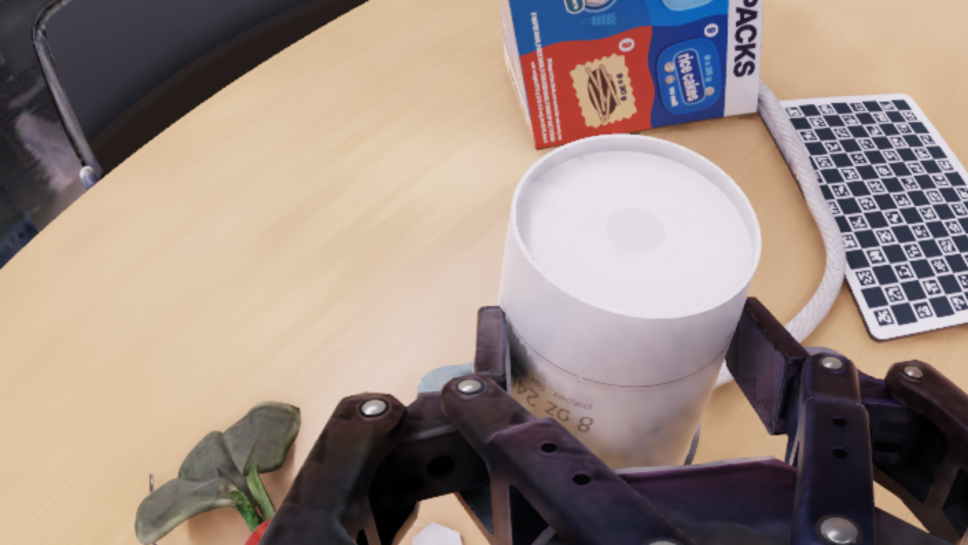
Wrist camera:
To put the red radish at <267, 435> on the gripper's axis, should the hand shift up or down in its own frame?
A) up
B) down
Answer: B) down
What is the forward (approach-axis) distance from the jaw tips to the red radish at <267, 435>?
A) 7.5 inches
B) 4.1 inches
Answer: A) 7.5 inches
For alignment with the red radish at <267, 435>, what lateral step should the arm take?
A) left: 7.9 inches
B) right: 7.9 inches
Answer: A) left: 7.9 inches
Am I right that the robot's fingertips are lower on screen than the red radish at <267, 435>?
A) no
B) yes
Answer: A) no
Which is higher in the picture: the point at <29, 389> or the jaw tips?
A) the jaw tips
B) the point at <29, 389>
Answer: A) the jaw tips
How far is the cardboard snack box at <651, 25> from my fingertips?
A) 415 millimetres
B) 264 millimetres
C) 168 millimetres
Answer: A) 415 millimetres
